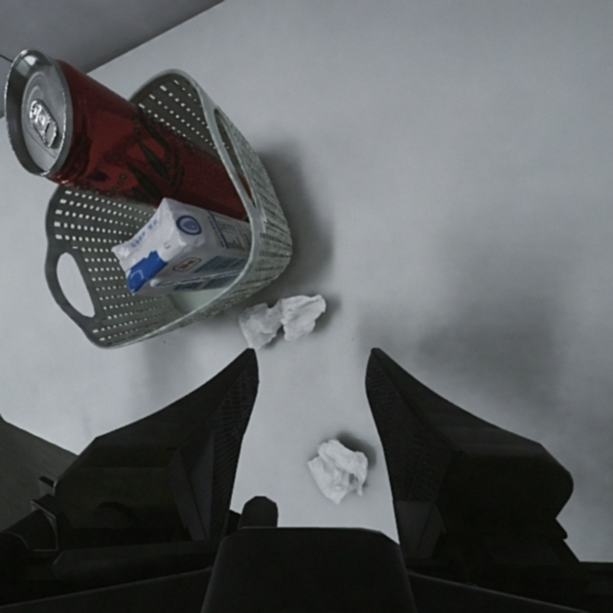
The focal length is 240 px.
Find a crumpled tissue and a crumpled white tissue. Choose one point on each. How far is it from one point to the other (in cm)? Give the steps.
Crumpled tissue: at (259, 316), depth ≈ 23.3 cm
Crumpled white tissue: at (336, 463), depth ≈ 23.4 cm
Difference in the image plane ≈ 16.4 cm
Depth difference = 23.4 − 23.3 = 0.1 cm
Distance = √(difference in the image plane² + depth difference²) = √(16.4² + 0.1²) = 16.4 cm
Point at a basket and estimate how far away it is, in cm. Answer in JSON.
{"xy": [250, 283], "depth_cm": 17.3}
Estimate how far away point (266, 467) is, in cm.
28.5
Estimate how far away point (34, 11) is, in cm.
24.5
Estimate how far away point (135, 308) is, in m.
0.263
